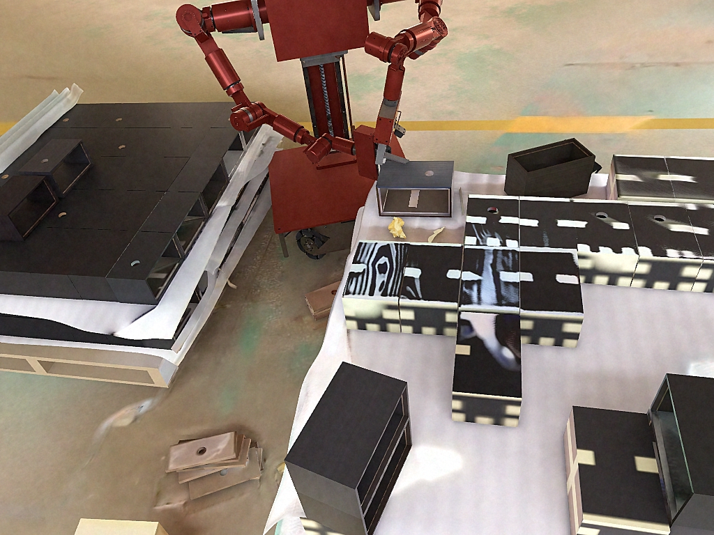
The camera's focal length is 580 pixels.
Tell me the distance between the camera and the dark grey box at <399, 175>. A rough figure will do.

Depth: 1.7m.

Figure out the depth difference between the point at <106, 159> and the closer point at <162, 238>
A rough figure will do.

0.4m farther.

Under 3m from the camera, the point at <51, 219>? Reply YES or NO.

YES.

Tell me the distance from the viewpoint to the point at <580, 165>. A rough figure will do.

The depth is 1.6m.

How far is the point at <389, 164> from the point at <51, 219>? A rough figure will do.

My estimate is 1.2m.

